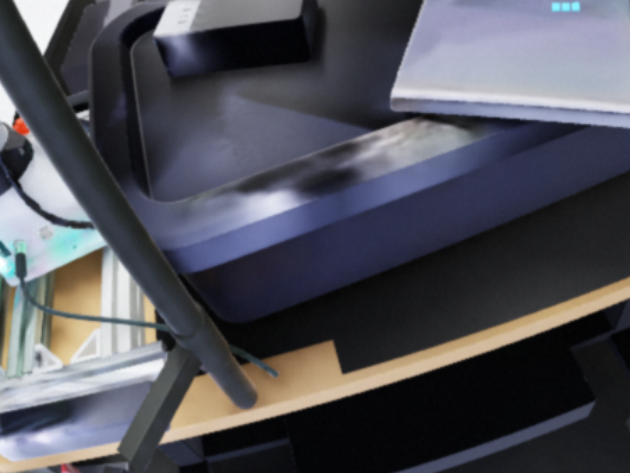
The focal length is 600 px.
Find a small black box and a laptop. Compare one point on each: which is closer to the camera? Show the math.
Small black box: pixel (226, 6), depth ≈ 58.2 cm
Laptop: pixel (505, 35), depth ≈ 51.9 cm
Comparison: 51.9 < 58.2
Closer to the camera: laptop
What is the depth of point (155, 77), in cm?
61.0
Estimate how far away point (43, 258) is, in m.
0.659
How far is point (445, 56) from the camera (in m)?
0.507
